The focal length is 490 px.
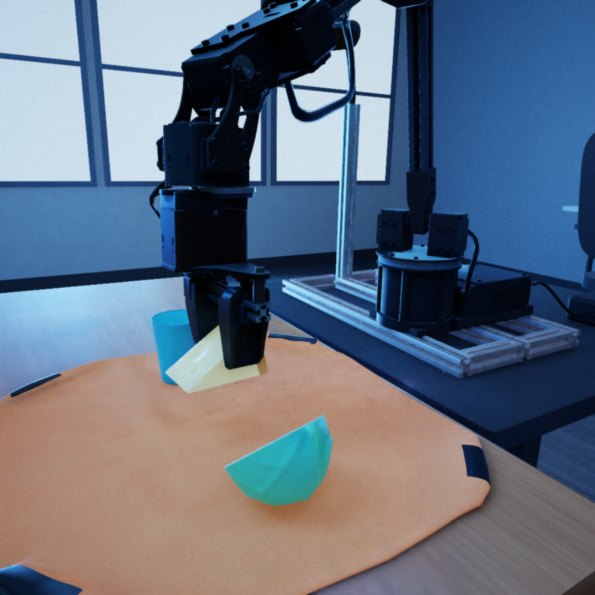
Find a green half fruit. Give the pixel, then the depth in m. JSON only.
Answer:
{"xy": [298, 468], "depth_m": 0.234}

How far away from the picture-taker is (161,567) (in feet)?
0.714

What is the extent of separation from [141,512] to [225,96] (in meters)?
0.229

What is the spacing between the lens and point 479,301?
0.571 meters

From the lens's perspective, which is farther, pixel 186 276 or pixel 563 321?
pixel 563 321

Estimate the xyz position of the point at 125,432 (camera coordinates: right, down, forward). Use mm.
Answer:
(-114, 89, 325)

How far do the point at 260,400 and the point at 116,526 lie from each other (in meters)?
0.148

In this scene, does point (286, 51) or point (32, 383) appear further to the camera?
point (32, 383)

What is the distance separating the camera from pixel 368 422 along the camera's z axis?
34.4 centimetres

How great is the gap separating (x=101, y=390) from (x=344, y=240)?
19.51 inches

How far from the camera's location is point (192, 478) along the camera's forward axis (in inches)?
10.98

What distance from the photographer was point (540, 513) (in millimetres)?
259

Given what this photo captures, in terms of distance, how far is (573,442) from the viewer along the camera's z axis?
176.0cm

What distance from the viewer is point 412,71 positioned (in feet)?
1.604

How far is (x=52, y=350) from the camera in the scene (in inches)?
18.40

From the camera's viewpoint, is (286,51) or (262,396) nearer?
(286,51)

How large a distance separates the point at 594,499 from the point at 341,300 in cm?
127.6

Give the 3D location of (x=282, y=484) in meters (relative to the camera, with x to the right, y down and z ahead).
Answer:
(-0.007, 0.089, 0.234)
